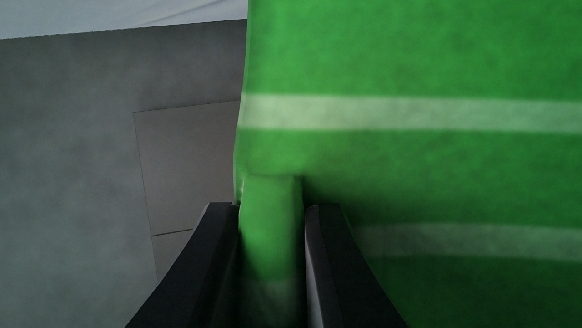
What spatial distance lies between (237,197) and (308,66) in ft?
0.092

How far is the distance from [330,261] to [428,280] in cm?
4.4

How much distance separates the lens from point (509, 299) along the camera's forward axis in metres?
0.117

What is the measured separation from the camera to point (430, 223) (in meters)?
0.112

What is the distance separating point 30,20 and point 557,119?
1975 millimetres

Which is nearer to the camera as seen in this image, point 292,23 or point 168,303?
point 168,303

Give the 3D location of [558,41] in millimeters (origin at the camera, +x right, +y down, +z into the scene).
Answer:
(49, -22, 100)

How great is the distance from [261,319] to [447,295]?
0.049m

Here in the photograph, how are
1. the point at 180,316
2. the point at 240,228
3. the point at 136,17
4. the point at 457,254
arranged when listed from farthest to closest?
the point at 136,17 > the point at 457,254 > the point at 240,228 > the point at 180,316

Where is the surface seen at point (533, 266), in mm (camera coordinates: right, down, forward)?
(50, 21, 114)

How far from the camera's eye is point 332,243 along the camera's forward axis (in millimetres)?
85

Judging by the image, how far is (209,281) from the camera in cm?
7.8

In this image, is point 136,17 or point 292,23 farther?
point 136,17

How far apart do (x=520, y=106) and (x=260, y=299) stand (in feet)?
0.199

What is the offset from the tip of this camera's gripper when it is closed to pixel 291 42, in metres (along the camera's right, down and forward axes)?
(0.003, -0.039, 0.000)

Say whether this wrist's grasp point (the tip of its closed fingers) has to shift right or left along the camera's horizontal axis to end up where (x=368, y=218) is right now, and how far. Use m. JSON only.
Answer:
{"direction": "right", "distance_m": 0.018}

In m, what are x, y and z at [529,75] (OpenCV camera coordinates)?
(0.044, -0.016, 0.102)

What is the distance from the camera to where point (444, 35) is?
0.102 m

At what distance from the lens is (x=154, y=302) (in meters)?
0.074

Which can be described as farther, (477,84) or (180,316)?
(477,84)

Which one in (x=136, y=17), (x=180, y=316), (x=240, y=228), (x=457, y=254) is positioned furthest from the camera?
(x=136, y=17)

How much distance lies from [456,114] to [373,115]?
1.6cm

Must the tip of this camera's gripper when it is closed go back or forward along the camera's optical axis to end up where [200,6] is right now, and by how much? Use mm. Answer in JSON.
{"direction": "forward", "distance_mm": 1810}

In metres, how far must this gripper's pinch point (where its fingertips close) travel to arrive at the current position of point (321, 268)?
0.025

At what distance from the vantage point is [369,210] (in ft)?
0.355

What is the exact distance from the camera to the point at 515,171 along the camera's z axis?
108 mm

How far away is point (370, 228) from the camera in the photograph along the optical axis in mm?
110
